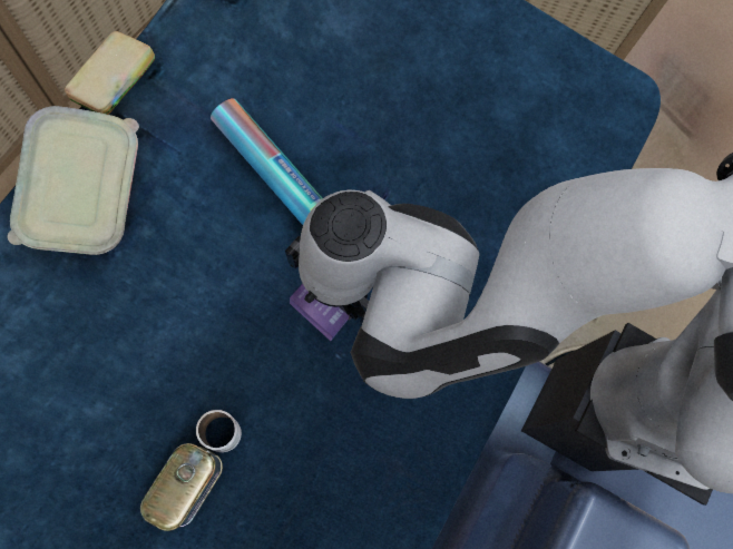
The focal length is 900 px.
Check whether the width of the off-white food container at pixel [78, 153] is under 0.35 m. Reply YES or NO. Answer: YES
how far is the blue cylindrical package at pixel [276, 166] from the yellow sponge at pixel [94, 89] in real life
Tell me briefly. Answer: About 0.27 m.
Tell me how long the yellow sponge at pixel [94, 89] is, end to end. Tell me briefly. Answer: 0.12 m end to end.
Can you tell how far the blue cylindrical package is from the camera? Tell me briefly. Answer: That's 1.23 m.
